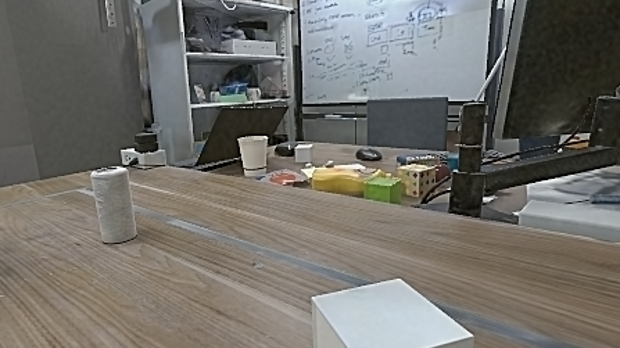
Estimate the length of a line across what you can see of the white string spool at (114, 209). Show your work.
Actual size ≈ 10.7 cm
Edges: (108, 168), (119, 243)
Size in the image = √((119 - 108)² + (243 - 168)²) = 76 px
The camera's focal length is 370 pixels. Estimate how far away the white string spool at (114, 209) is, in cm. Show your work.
Depth = focal length × actual size / size in the image = 370 × 10.7 / 76 = 52.1 cm
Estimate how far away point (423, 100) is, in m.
1.80
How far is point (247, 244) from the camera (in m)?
0.49
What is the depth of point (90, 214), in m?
0.67
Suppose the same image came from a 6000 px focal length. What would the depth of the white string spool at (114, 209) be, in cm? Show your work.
Depth = focal length × actual size / size in the image = 6000 × 10.7 / 76 = 844.7 cm
